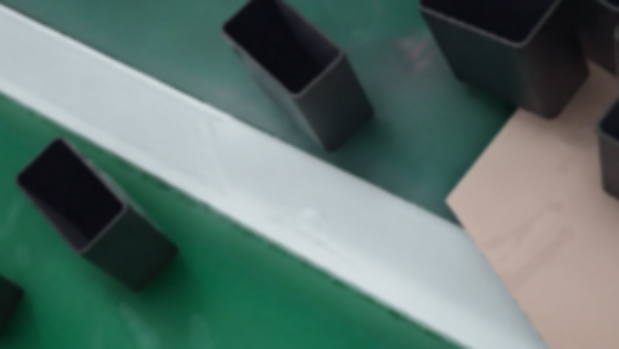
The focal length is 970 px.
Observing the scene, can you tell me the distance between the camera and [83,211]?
45.7cm

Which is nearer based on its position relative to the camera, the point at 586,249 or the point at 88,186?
the point at 586,249

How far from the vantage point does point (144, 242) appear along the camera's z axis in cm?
41.1

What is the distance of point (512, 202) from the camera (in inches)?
15.06

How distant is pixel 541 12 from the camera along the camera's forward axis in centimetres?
37.9

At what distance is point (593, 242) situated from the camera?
0.365 metres

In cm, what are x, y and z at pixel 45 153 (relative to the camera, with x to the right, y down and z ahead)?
(-11.3, -0.9, 41.9)

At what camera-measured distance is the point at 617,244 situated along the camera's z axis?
0.362 metres

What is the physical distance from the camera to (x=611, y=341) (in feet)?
1.140

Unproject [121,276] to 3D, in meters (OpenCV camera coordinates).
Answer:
(-0.080, 0.043, 0.414)

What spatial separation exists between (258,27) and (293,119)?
4.3cm

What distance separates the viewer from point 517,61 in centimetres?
36.2

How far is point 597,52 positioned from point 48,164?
0.773ft

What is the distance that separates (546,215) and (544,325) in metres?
0.044

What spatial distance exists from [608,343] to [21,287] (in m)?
0.261

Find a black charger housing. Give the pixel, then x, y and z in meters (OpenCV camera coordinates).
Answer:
(280, 68), at (-0.013, -0.049, 0.452)

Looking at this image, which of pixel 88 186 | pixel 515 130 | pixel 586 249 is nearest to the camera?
pixel 586 249

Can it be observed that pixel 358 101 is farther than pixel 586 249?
Yes
